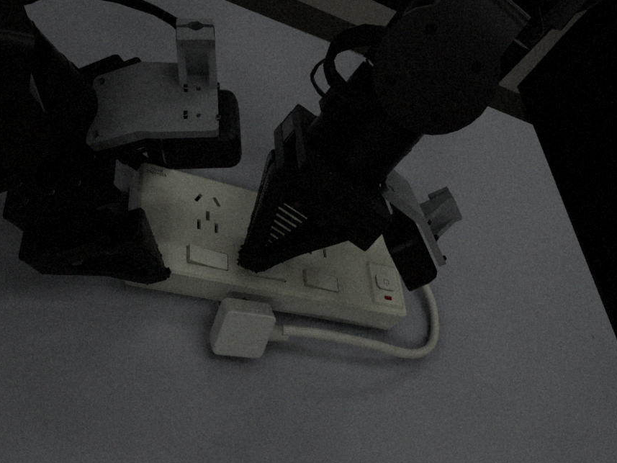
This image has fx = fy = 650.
Need the camera-distance difference: the spot at (x=546, y=378) minus the white power cord @ (x=400, y=351). (in centimeters) Digits only. -> 10.7
Need the camera-distance difference: the spot at (x=507, y=51) minus the spot at (x=397, y=329). (in centimeters) Digits only. -> 129.5
What's the spatial distance between the white power cord @ (x=400, y=351) and the spot at (x=397, y=329)? (in centimeters) Digits only. -> 5.2
Give the depth of the spot at (x=363, y=181) relative to the camera. (in centimeters) Digits only. -> 39.0
The spot at (x=402, y=209) is how far from the camera? (in centimeters) Digits only. -> 39.8
Find the real distance, not the image one, between the spot at (x=162, y=63) and the spot at (x=363, y=181). (in centimeters) Digits only. -> 13.2
Give me the direct distance from the spot at (x=402, y=209) to the spot at (x=382, y=120). (in centimeters) Digits only. -> 5.9
How far does the spot at (x=382, y=120) lie from the point of view of this shot? (in centimeters) Digits only. -> 37.1
